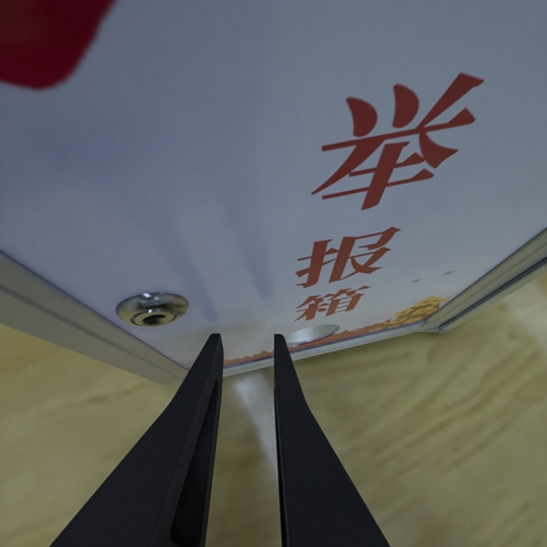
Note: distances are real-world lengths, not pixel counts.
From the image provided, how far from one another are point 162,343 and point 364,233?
85mm

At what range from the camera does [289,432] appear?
80 mm

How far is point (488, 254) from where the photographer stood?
4.57 inches

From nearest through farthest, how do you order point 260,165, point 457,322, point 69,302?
point 260,165 < point 69,302 < point 457,322

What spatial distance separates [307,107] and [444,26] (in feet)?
0.059

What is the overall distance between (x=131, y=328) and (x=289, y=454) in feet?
0.199

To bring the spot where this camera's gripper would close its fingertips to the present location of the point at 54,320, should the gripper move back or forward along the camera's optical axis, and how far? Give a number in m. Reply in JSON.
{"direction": "back", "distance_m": 0.042}

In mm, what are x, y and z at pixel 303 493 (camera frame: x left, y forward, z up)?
(-6, 67, -44)

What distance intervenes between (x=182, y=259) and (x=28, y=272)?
2.9 centimetres

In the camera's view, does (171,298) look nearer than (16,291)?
No

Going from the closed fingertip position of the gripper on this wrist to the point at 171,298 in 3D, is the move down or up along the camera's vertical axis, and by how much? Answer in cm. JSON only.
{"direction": "up", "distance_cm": 1.9}

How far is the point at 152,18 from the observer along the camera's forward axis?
0.106 ft

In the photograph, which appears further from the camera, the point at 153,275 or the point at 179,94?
the point at 153,275

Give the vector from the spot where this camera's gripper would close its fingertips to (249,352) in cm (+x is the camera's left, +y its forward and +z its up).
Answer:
(0.3, 4.5, -1.4)

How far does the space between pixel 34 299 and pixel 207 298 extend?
4.1 centimetres

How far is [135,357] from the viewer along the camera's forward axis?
12.5cm

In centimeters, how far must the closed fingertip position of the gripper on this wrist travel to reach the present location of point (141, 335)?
3.7

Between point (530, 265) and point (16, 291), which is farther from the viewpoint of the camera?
point (530, 265)

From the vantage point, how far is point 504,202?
0.083 metres

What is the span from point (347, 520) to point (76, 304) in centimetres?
7.4

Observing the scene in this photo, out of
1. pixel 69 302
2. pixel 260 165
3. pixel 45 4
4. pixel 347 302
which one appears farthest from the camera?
pixel 347 302

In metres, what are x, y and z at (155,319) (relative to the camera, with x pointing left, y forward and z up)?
(0.032, 0.092, -0.013)

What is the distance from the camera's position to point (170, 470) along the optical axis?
0.232 ft

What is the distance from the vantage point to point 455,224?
8.9 cm

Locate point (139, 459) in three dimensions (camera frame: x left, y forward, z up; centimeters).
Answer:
(2.9, 7.3, -4.1)

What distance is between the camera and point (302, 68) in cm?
4.0

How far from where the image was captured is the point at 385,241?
88mm
